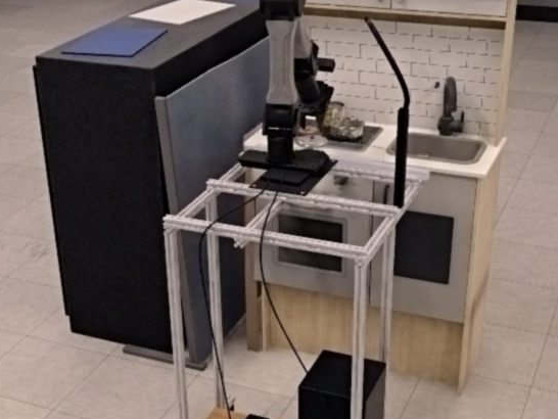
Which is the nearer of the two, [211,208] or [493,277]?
[211,208]

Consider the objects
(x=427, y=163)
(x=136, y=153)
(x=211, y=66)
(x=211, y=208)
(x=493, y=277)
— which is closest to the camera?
(x=211, y=208)

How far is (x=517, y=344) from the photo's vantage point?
9.753ft

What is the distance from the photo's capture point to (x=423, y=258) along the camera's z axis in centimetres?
259.8

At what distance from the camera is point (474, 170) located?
8.089 feet

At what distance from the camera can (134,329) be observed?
294.7cm

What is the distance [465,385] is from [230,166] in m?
0.953

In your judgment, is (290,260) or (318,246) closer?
(318,246)

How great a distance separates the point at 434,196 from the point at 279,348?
2.475ft

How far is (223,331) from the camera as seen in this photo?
9.845ft

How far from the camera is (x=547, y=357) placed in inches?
114.55

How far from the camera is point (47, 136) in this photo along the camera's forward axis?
2.779 meters

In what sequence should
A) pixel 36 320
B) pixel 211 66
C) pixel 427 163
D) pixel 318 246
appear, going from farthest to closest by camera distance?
pixel 36 320, pixel 211 66, pixel 427 163, pixel 318 246

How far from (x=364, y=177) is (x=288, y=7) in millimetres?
442

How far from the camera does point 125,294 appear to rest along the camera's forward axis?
2.905 m

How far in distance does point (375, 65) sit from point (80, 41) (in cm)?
84.8

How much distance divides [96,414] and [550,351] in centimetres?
136.9

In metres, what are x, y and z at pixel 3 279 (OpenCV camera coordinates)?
(-0.979, 0.248, 3.389)

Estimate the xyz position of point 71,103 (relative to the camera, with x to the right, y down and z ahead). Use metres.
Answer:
(-0.582, -0.296, 2.702)

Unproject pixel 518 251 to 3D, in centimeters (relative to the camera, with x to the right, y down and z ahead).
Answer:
(86.9, 15.5, 354.2)

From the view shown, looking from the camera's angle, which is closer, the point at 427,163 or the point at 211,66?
the point at 427,163

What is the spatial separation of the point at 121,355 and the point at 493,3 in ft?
4.838

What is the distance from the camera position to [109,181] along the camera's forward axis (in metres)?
2.757
